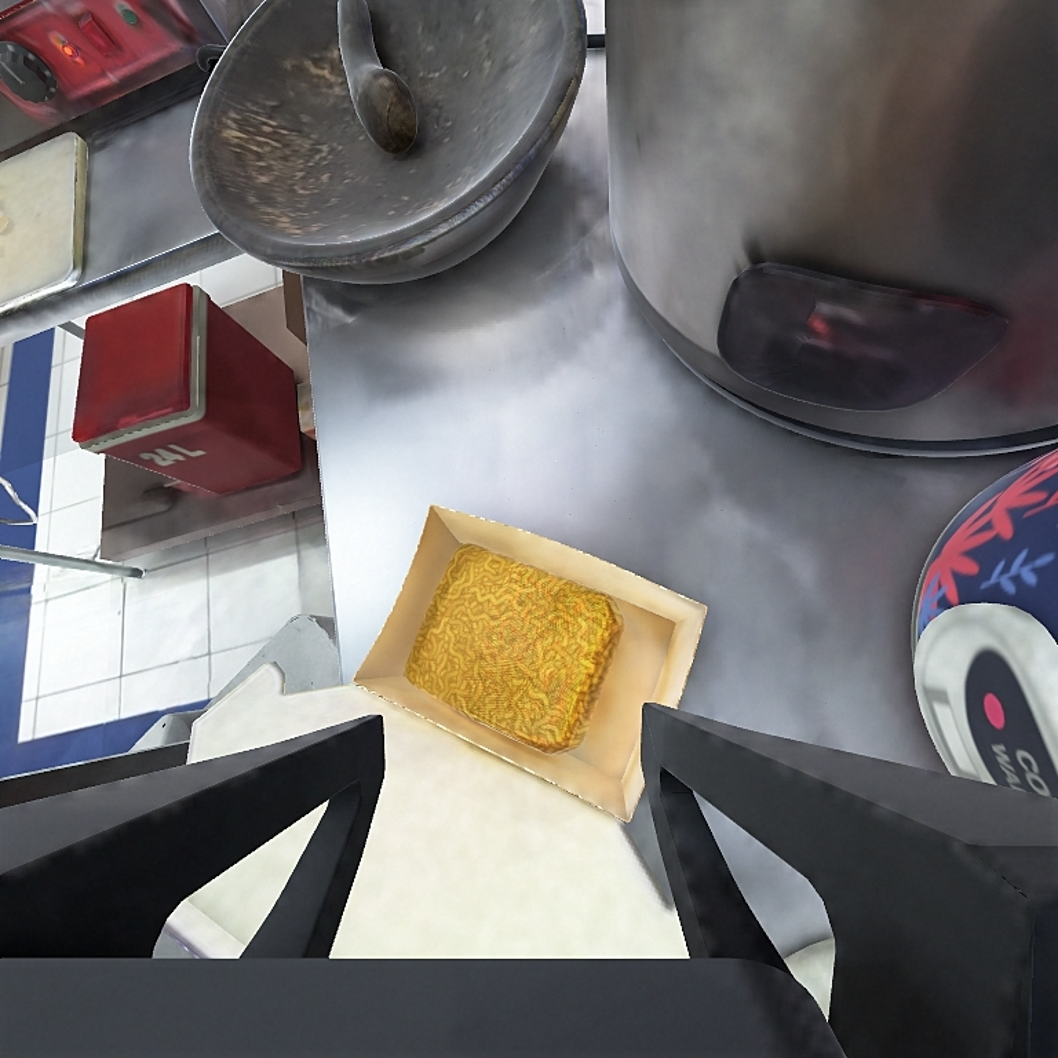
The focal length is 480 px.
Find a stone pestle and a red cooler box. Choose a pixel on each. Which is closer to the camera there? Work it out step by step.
Stone pestle: at (362, 65), depth ≈ 40.1 cm
Red cooler box: at (214, 394), depth ≈ 100.2 cm
Compare the depths: 40.1 < 100.2
Answer: stone pestle
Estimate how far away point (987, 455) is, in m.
0.305
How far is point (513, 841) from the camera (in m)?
0.230
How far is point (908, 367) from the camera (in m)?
0.227
